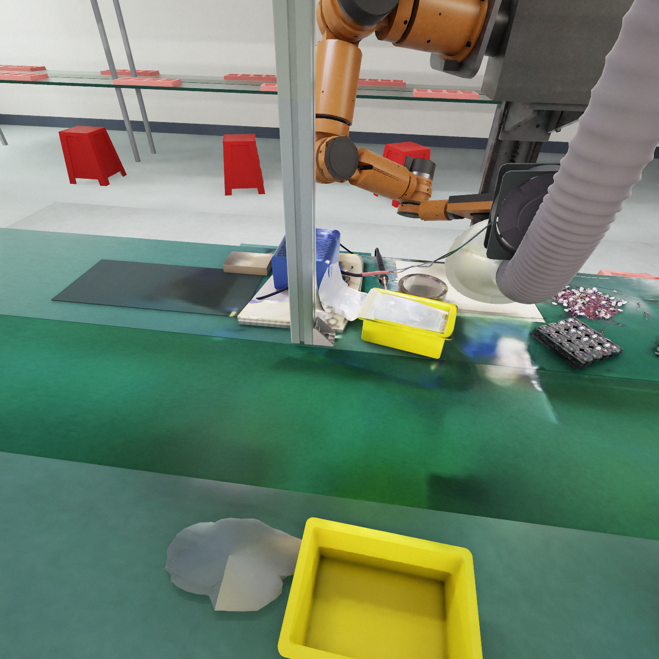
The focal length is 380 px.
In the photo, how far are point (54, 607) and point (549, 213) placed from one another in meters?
0.67

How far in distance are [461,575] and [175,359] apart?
0.52 metres

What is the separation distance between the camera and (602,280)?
88.1 cm

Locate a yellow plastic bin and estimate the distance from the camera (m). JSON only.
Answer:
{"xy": [375, 327], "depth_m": 0.664}

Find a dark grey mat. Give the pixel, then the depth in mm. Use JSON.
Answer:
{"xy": [131, 291], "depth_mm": 796}

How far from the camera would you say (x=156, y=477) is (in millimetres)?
474

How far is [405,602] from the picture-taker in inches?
14.70

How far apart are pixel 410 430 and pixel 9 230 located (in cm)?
116.7

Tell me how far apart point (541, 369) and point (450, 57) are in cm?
75.8

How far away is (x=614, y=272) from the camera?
145.6cm

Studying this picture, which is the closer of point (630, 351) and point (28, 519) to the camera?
point (28, 519)

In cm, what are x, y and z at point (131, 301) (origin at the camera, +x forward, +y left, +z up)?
(76.8, 40.4, 5.7)

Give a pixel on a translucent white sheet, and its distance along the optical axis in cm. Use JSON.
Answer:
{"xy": [329, 293], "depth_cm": 73.8}

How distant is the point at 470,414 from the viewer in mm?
564

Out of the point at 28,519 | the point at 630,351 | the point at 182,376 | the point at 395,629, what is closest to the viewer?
the point at 395,629

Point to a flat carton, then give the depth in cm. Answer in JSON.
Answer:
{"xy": [256, 262], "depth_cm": 86.6}

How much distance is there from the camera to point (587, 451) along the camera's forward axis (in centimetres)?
51.9

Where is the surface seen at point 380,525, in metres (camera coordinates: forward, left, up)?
(0.433, -0.058, -0.226)

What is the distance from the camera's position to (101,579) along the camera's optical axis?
15.16 inches

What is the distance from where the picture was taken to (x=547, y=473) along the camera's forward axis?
49.1 centimetres

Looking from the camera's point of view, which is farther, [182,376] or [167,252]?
[167,252]
